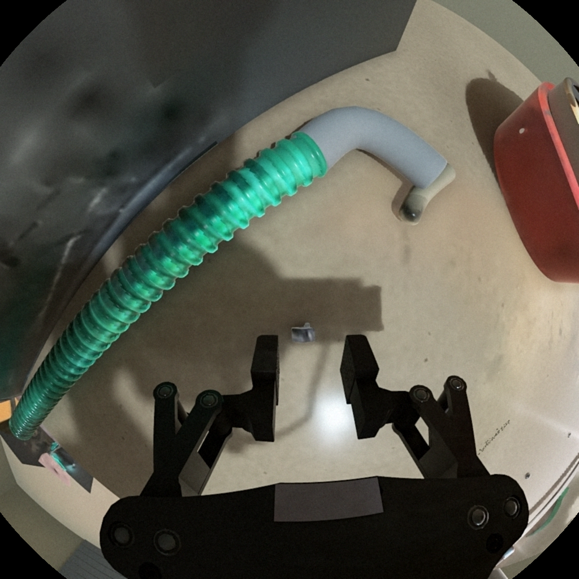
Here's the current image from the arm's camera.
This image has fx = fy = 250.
The estimated distance from the spot at (219, 428) to the green ribbed hose at (166, 254) is 68 mm.
Straight-line distance, the spot at (158, 271) to the spot at (122, 91): 72 mm.
The 3D distance between the spot at (146, 294) and the spot at (359, 121) comes to 122 mm.
The camera sees the green ribbed hose at (166, 254) at a depth of 92 mm.
